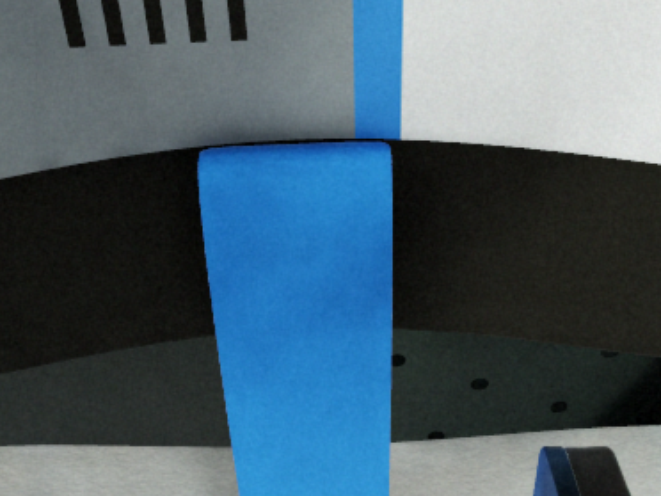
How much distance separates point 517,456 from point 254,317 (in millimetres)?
110

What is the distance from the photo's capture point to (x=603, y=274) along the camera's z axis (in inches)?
7.23

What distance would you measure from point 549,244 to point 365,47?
0.047m

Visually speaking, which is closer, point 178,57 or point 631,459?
point 178,57

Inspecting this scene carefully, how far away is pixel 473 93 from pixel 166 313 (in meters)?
0.060

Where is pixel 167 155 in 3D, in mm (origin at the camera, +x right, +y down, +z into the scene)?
(-22, -13, 163)

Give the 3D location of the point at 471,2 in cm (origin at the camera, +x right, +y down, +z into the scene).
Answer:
(1.7, -2.9, 14.5)

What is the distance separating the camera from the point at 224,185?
6.07 inches

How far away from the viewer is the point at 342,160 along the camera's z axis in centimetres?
15.4

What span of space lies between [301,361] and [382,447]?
0.081 feet

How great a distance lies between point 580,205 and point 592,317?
0.024 meters

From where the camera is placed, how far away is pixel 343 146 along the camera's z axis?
0.156m

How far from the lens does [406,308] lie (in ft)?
0.601

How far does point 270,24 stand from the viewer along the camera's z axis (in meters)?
0.146

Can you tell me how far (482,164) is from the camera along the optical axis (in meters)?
0.166

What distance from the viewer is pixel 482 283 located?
182 mm

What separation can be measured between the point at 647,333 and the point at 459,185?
1.86 inches

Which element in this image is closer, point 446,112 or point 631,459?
point 446,112

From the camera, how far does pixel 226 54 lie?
149 millimetres

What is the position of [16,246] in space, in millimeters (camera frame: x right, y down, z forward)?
(-46, 0, 176)
